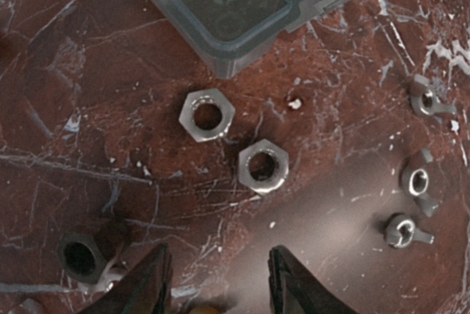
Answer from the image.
Q1. Right or left: which way to slide the gripper toward the dark nut at pixel (101,242)? Reply in plain English.
A1. To center on the dark nut at pixel (101,242), the arm must translate left.

Q2. Looking at the wrist camera feed, what's the up/down separation between the small silver wing nut at pixel (423,157) and the gripper's pointing line? Reply in plain English.
A2. In the gripper's frame, the small silver wing nut at pixel (423,157)'s up/down displacement from the approach line is 2.1 cm up.

Q3. Estimate depth: the small silver wing nut at pixel (423,157). Reply in plain English.
A3. The small silver wing nut at pixel (423,157) has a depth from the camera of 11.6 cm.

Q4. How much should the claw move across and up or down to aim at the spot at pixel (451,151)? Reply in plain English.
A4. Aligning the claw with the spot at pixel (451,151) in the gripper frame takes 15.9 cm to the right and 1.7 cm up.

Q5. Gripper pointing at the silver nut at pixel (268,186) with under 0.97 cm of offset from its axis? Return a boolean.
A5. false

Q6. Is the small silver wing nut at pixel (423,157) on the gripper's right or left side? Reply in plain English.
A6. In this image, the small silver wing nut at pixel (423,157) sits on the gripper's right.

